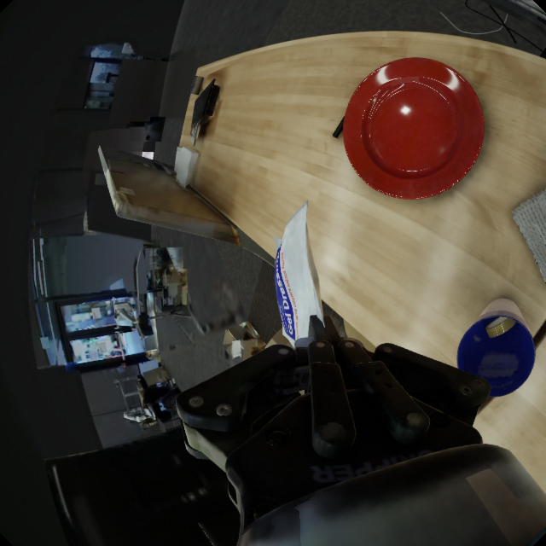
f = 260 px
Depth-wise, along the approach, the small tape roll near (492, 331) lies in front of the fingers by 7.3cm.
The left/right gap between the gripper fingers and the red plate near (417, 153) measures 20.6cm right.
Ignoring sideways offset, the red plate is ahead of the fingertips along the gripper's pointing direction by 23.0cm.
